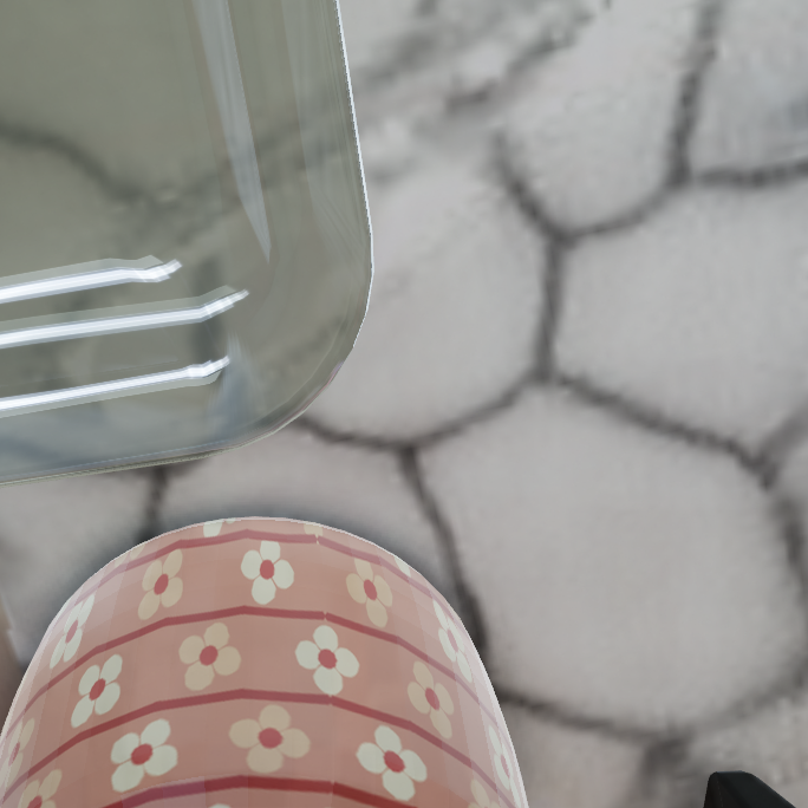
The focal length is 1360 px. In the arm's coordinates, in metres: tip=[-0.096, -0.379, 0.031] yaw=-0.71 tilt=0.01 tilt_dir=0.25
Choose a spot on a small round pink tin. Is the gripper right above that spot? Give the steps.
Small round pink tin: pixel (362, 603)
Going straight down, the gripper lands at: (249, 622)
Gap right in the picture: about 0.009 m
Gap up in the picture: about 0.012 m
Picture right, in the arm's axes = (cos(yaw), sin(yaw)) = (cos(-0.71), sin(-0.71)) = (0.758, -0.652)
Picture up, in the arm's axes = (-sin(yaw), cos(yaw)) = (0.652, 0.758)
Move = gap right * picture right + gap up * picture up = 0.009 * (0.758, -0.652) + 0.012 * (0.652, 0.758) = (0.015, 0.003) m
Goal = tip + move = (-0.096, -0.379) + (0.015, 0.003) = (-0.081, -0.376) m
Length of the move = sqrt(0.015^2 + 0.003^2) = 0.015 m
Lined up (within 0.02 m)? 0.015 < 0.02, so yes
